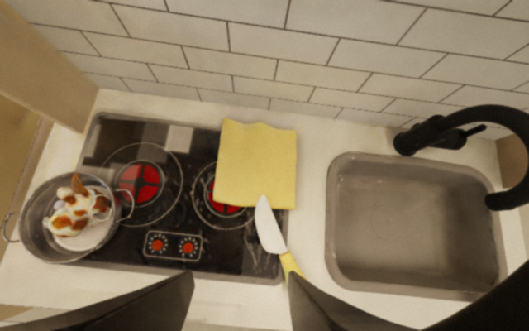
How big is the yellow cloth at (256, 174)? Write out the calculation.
Actual span ~ 11.5 cm
Endpoints: (252, 206), (263, 123)
Span in pixels = sqrt((263 - 252)**2 + (206 - 123)**2) = 84 px
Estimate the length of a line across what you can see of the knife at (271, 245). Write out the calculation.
Actual span ~ 2.5 cm
Endpoints: (264, 249), (283, 240)
Span in pixels = sqrt((283 - 264)**2 + (249 - 240)**2) = 21 px
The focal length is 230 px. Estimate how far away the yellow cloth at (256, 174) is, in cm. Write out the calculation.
Depth = focal length * actual span / span in pixels = 230 * 11.5 / 84 = 31.5 cm
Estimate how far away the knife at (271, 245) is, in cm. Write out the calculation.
Depth = focal length * actual span / span in pixels = 230 * 2.5 / 21 = 27.4 cm
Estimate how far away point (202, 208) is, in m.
0.294
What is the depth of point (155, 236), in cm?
28.1
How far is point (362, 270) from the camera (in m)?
0.335
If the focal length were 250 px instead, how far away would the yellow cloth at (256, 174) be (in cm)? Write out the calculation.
Depth = focal length * actual span / span in pixels = 250 * 11.5 / 84 = 34.2 cm
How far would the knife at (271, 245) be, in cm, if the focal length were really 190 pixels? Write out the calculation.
Depth = focal length * actual span / span in pixels = 190 * 2.5 / 21 = 22.6 cm
